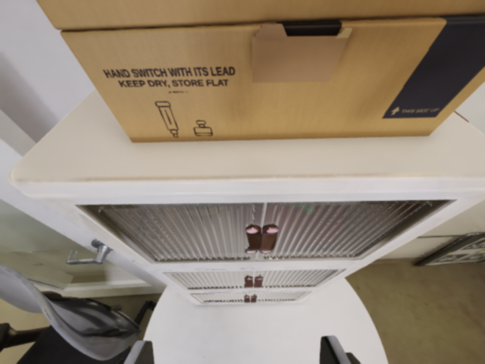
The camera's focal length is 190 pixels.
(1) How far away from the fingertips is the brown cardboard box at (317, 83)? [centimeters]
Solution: The distance from the fingertips to the brown cardboard box at (317, 83) is 17.8 cm.
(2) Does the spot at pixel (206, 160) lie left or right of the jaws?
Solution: To center on the spot at pixel (206, 160), the arm must translate left.
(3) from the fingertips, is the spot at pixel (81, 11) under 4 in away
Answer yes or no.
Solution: No.
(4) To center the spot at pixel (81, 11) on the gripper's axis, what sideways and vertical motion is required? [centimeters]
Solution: The alignment correction needed for the spot at pixel (81, 11) in gripper coordinates is 9.1 cm to the left and 18.0 cm up.
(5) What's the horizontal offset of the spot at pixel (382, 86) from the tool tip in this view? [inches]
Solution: Laterally, the spot at pixel (382, 86) lies away from the gripper tips by 4.6 in to the right.
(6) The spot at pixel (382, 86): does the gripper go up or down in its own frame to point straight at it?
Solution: To aim directly at the spot at pixel (382, 86), the end effector must shift, in its own frame, up.
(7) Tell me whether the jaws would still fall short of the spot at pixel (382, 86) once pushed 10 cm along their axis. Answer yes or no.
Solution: No.
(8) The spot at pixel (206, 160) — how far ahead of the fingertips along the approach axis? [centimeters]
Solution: In the gripper's forward direction, the gap from the tips to the spot at pixel (206, 160) measures 8.1 cm.
